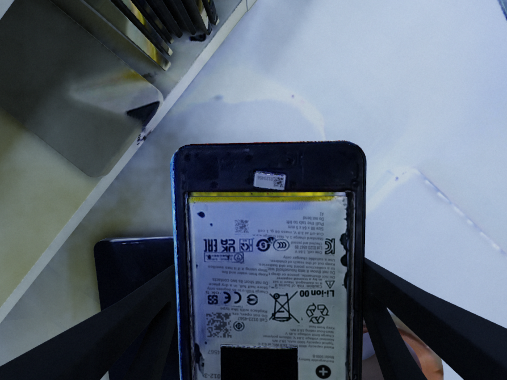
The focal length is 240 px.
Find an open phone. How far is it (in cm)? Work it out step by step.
Pixel: (242, 328)
Endpoints: (175, 266), (363, 266)
Apparent size = 363 − 175 = 188 px
Real size ≈ 7.8 cm
Distance from the camera = focal length × real size ÷ apparent size = 240 × 7.8 ÷ 188 = 10.0 cm
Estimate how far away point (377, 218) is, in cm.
18.4
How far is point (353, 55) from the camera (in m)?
0.175
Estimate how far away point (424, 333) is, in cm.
6.3
